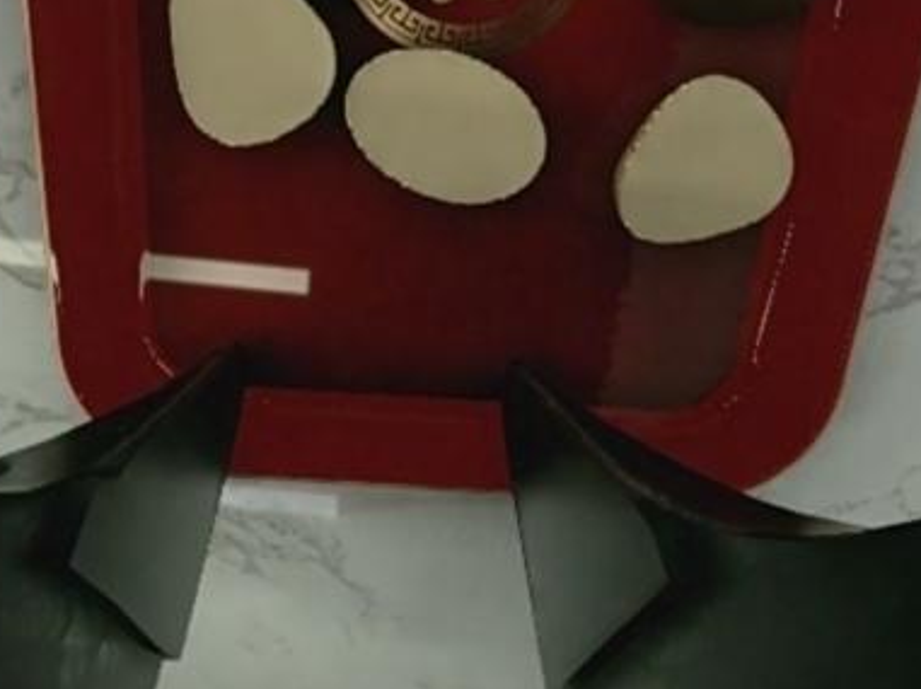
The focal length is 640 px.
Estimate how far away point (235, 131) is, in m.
0.126
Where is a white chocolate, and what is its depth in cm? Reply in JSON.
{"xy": [433, 114], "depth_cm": 12.6}
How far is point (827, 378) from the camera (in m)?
0.135
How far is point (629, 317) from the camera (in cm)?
15.0
